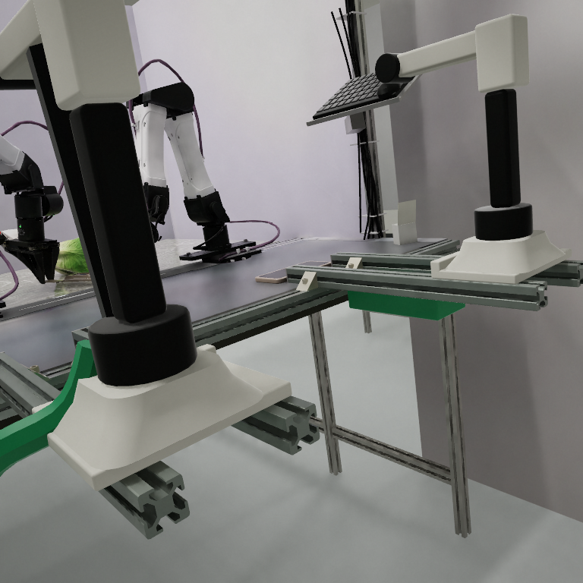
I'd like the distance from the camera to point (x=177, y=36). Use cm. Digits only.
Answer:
181.8
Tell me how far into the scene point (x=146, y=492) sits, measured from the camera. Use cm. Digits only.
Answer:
31.7
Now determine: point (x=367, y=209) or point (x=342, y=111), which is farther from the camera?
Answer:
point (x=367, y=209)
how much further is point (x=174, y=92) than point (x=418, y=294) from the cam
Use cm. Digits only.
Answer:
44.7
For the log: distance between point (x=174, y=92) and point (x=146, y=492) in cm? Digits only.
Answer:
106.1
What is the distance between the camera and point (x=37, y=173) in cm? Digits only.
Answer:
123.8
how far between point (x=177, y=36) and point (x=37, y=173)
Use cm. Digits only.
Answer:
85.3
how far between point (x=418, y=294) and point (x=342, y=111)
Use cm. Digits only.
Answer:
49.3
